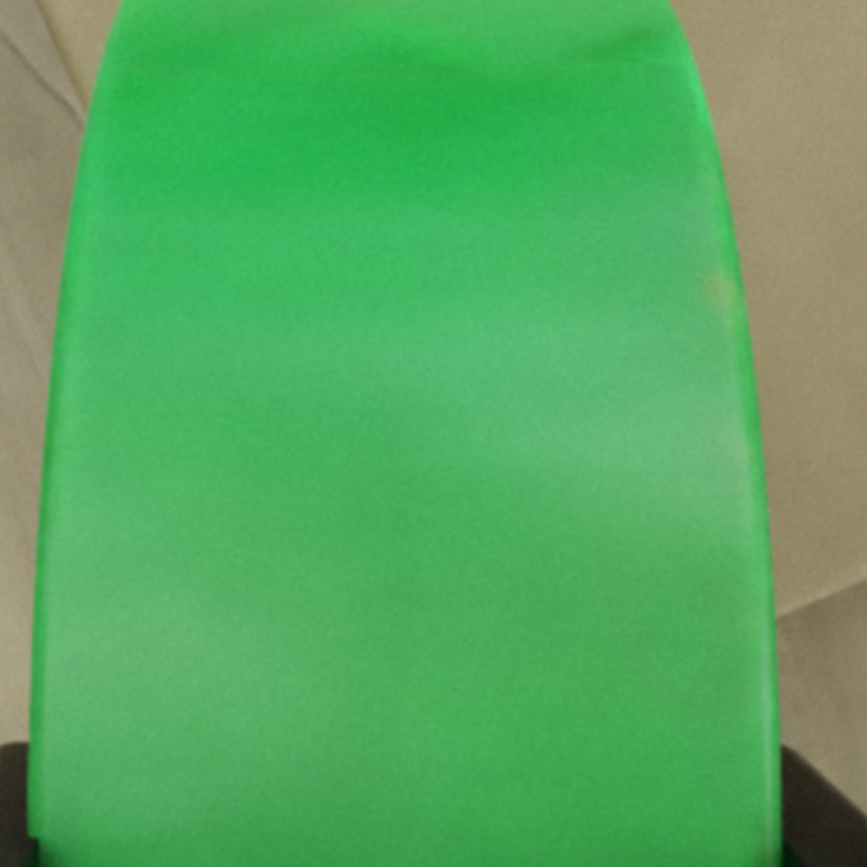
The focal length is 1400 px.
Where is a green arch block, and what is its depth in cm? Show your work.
Position in the image: (268, 498)
Endpoints: (34, 577), (773, 577)
Span in pixels = 773 - 34 = 739 px
Real span ~ 4.0 cm
Depth = focal length * real span / span in pixels = 1400 * 4.0 / 739 = 7.6 cm
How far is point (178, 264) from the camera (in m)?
0.082
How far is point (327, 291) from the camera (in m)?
0.081
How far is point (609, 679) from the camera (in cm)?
7.4
